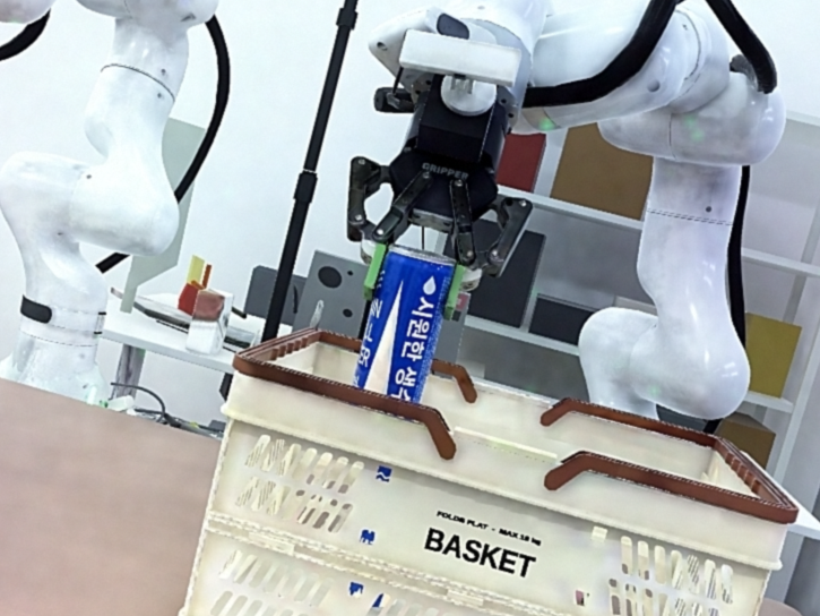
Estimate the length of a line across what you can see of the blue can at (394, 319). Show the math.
True span ≈ 5.2 cm
Opposite edges: (369, 313), (439, 331)
Apparent span = sqrt((439 - 369)^2 + (331 - 313)^2) = 72 px
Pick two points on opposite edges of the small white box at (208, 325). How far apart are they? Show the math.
True span ≈ 12.1 cm
Opposite edges: (202, 353), (217, 290)
Apparent span = sqrt((217 - 202)^2 + (353 - 290)^2) = 65 px
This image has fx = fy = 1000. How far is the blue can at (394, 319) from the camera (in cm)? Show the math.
Distance = focal length * true span / apparent span = 1000 * 5.2 / 72 = 72.2 cm
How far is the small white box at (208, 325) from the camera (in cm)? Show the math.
Distance = focal length * true span / apparent span = 1000 * 12.1 / 65 = 186.2 cm
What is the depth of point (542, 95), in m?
0.83
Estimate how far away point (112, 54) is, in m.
1.43
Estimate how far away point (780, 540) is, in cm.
63.2
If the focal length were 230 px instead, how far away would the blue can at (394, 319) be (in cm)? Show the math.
Distance = focal length * true span / apparent span = 230 * 5.2 / 72 = 16.6 cm
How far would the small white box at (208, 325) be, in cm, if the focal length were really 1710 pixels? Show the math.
Distance = focal length * true span / apparent span = 1710 * 12.1 / 65 = 318.3 cm
